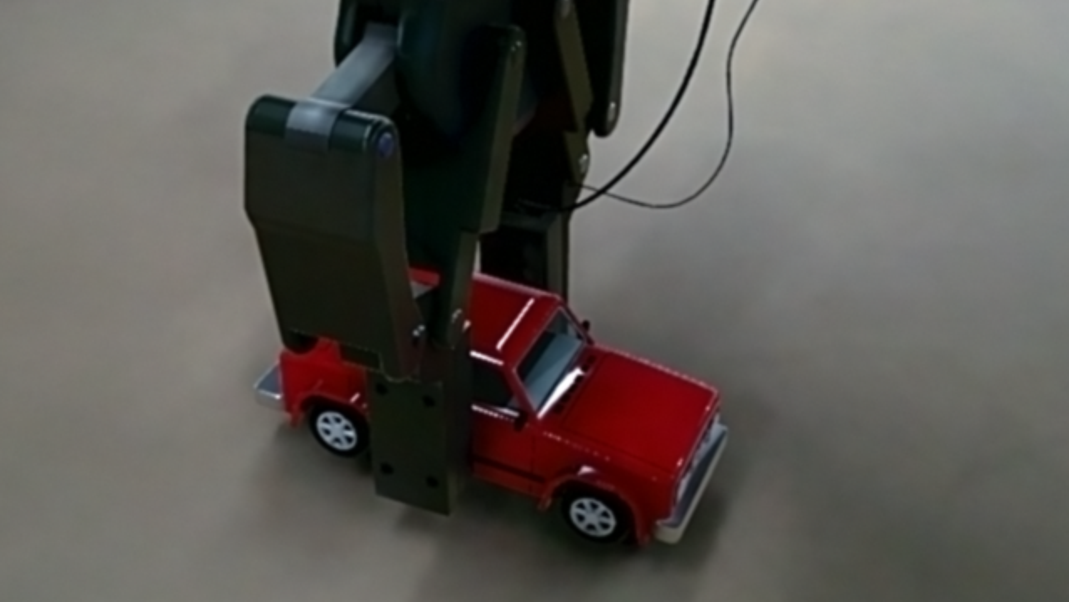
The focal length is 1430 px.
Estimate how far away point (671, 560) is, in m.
0.346
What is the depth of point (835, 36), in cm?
58.2
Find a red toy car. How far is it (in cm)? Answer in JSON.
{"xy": [595, 458], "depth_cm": 33.4}
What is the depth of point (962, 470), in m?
0.374
